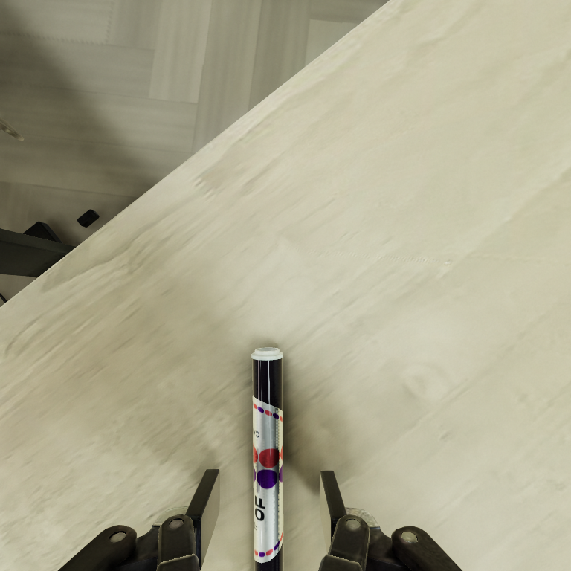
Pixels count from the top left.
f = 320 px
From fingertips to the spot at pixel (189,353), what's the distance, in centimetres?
8.0 cm
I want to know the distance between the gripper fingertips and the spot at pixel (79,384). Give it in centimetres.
11.4 cm
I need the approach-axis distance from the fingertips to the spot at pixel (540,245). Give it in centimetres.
0.5 cm
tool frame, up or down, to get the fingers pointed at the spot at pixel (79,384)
Up
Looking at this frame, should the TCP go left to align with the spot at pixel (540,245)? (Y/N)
N
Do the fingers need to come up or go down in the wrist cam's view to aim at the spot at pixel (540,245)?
Up
